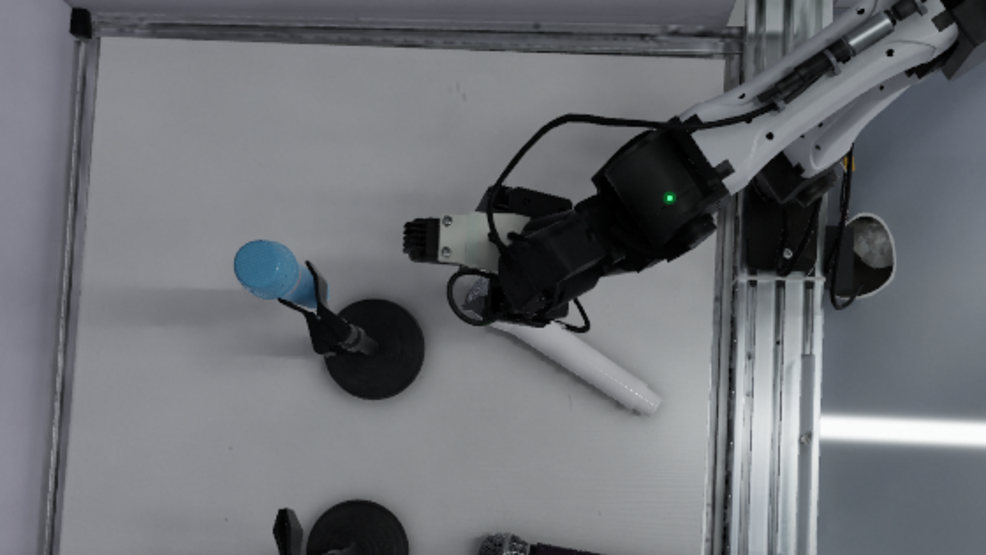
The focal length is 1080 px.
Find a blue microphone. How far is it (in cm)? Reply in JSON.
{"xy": [287, 282], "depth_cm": 83.6}
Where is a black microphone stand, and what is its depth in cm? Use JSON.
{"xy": [372, 330], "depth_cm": 116.4}
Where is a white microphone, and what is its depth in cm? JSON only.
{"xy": [581, 362], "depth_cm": 113.1}
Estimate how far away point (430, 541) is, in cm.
116.6
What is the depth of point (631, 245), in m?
0.77
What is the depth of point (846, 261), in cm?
114.2
